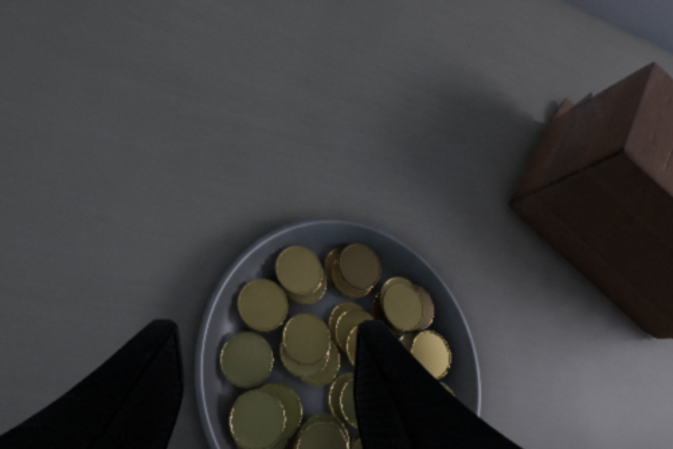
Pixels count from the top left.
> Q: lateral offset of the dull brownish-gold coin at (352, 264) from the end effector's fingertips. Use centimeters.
right 5.0 cm
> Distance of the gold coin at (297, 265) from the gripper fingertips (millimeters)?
192 mm
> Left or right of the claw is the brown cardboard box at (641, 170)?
right
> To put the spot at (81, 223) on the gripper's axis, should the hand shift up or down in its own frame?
down
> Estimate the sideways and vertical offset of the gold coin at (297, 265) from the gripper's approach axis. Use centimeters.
right 1.1 cm, then down 6.6 cm
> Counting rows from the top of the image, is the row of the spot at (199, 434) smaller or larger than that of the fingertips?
larger
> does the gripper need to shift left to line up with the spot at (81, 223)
yes
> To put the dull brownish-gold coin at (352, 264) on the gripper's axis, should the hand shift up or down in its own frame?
down
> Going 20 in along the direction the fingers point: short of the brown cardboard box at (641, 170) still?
no
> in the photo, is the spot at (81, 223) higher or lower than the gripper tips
higher
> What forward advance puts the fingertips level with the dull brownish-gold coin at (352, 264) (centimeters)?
19.4 cm
